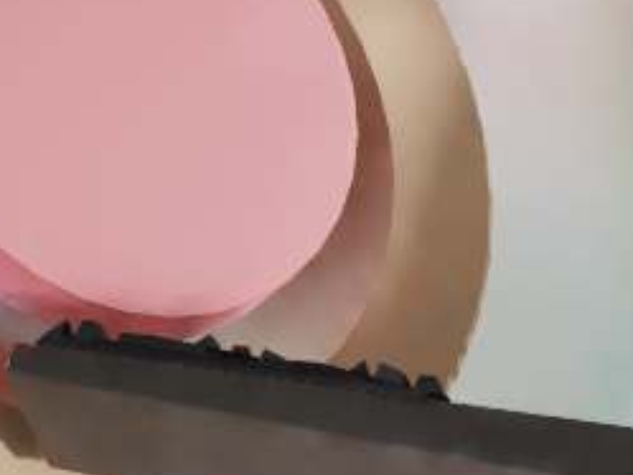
Can you tell how far the spot at (552, 115) is from the camera in centimetres? 58.5
What is the depth value of the spot at (514, 118) in centimetres? 58.2
Estimate how far from the lens the spot at (47, 1) is. I need it in centimetres. 46.3
Next, the distance between the spot at (69, 107) and the spot at (552, 115). I need it in centimetres. 14.1
